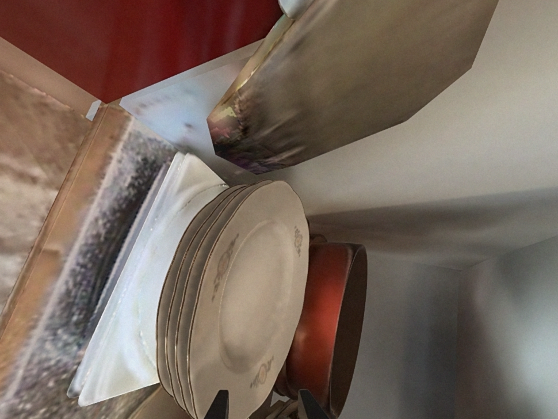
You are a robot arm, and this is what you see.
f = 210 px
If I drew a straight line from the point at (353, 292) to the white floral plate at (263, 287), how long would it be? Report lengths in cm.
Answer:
31.7
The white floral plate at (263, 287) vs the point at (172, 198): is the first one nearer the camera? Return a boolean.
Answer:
False
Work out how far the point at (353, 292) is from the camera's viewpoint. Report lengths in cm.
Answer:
44.2
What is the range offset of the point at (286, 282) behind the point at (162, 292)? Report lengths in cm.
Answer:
12.3
